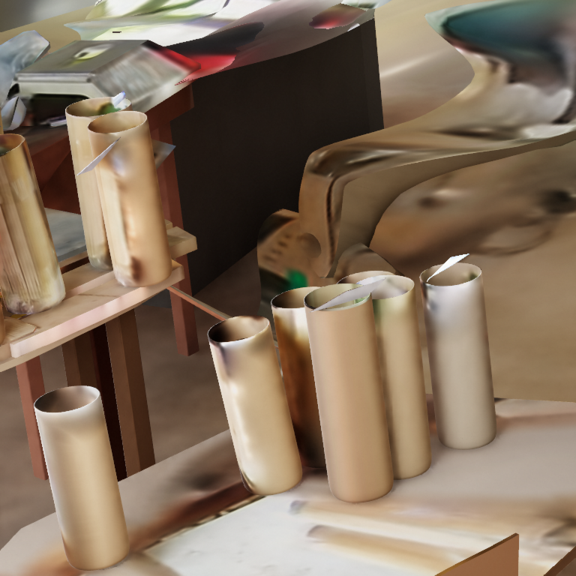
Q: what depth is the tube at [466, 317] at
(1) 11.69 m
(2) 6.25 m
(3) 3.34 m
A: 3
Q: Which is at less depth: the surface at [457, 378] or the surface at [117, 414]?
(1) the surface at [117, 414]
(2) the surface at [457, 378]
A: 2
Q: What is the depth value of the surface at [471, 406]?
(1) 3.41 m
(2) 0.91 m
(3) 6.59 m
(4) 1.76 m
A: 1
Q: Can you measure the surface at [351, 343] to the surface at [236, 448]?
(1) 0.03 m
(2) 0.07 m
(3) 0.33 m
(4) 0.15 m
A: 3
